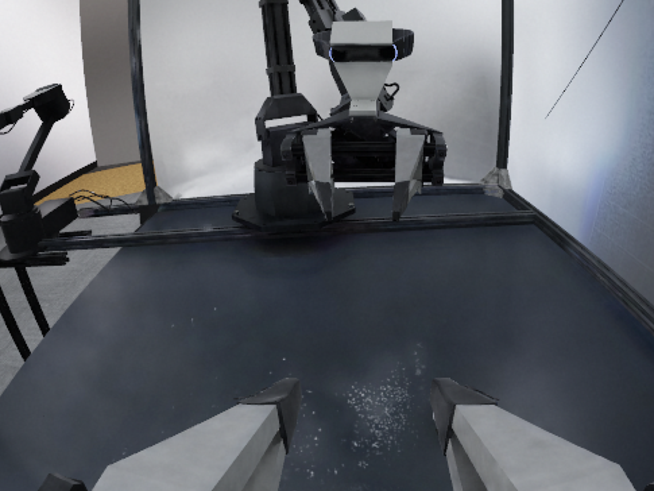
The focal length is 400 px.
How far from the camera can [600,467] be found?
5.9 centimetres

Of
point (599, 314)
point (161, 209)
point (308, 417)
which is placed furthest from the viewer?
point (161, 209)

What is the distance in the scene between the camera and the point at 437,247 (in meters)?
0.592

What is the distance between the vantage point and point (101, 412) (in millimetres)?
322

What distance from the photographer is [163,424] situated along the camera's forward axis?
313 millimetres

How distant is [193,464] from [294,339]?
0.350 meters

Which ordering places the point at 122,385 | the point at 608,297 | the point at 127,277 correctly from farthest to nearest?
the point at 127,277 → the point at 608,297 → the point at 122,385

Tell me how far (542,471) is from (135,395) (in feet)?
1.235

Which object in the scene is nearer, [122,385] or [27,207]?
[122,385]

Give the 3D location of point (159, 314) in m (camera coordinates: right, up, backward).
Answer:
(-0.210, -0.086, -0.471)

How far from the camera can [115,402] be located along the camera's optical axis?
1.097 ft

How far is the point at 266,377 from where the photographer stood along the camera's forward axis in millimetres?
368

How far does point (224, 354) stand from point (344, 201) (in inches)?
13.98

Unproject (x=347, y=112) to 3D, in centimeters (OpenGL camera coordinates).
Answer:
(1.8, 12.6, -36.7)

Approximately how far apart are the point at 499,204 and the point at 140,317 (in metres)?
0.664

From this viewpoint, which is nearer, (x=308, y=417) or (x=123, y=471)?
(x=123, y=471)

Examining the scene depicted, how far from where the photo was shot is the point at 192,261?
23.70 inches

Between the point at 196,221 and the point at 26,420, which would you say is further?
the point at 196,221

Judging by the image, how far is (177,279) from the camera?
55.0 centimetres

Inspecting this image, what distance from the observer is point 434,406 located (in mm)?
127

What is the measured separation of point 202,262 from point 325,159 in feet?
1.110

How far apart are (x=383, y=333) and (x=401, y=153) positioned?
0.193m

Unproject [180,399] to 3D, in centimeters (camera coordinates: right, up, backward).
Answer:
(-13.9, -14.3, -34.1)
